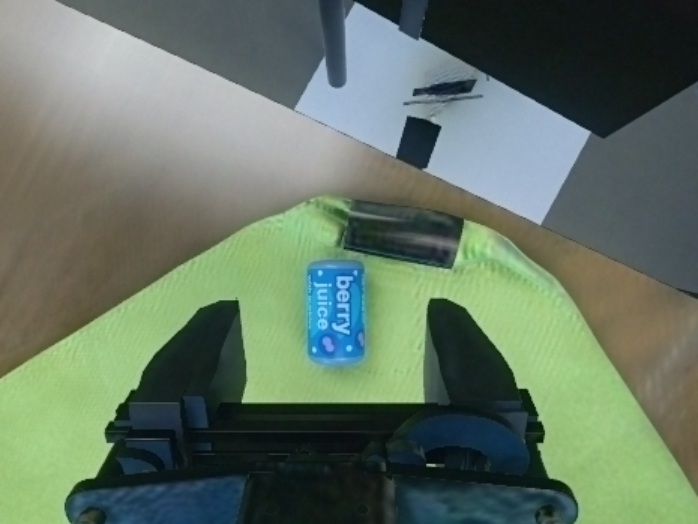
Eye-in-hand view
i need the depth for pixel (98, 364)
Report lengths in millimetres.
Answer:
221 millimetres
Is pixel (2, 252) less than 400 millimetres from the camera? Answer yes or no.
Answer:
yes
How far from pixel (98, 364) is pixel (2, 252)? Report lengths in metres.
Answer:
0.058 metres
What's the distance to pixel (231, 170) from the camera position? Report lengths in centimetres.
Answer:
22.7 centimetres
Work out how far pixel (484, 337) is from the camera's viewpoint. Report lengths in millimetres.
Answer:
144 millimetres
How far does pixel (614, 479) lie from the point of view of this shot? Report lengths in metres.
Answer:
0.217 metres
